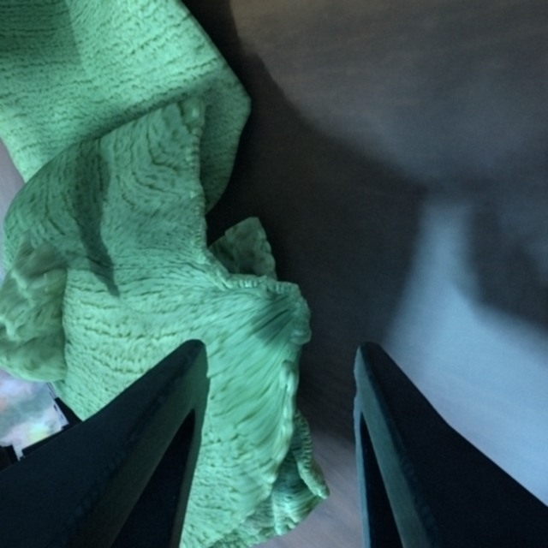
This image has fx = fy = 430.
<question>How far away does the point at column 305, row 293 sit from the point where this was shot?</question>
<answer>0.154 meters</answer>
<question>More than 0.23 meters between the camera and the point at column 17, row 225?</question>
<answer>No</answer>
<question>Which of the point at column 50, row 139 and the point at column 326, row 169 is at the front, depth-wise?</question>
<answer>The point at column 326, row 169</answer>
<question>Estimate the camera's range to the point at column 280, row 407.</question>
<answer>0.112 meters</answer>
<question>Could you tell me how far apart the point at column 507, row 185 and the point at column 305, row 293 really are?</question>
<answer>0.078 meters</answer>
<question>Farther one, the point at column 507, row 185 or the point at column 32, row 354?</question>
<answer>The point at column 32, row 354</answer>
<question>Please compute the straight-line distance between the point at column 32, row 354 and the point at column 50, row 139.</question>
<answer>0.088 meters</answer>
